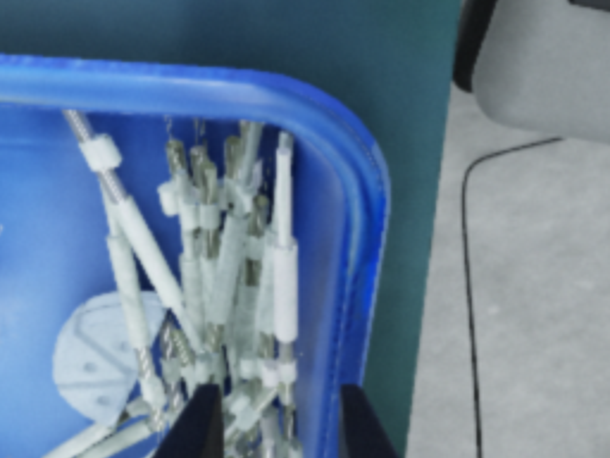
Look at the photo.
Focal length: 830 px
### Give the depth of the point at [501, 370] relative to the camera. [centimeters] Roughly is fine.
Somewhere near 123 cm.

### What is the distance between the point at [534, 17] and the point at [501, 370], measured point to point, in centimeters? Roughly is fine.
Around 66 cm.

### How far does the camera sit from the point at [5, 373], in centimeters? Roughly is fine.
I'd estimate 21 cm.

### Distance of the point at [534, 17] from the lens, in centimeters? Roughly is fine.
Close to 70 cm.

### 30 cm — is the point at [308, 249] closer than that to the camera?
Yes.

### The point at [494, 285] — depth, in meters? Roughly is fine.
Roughly 1.12 m.

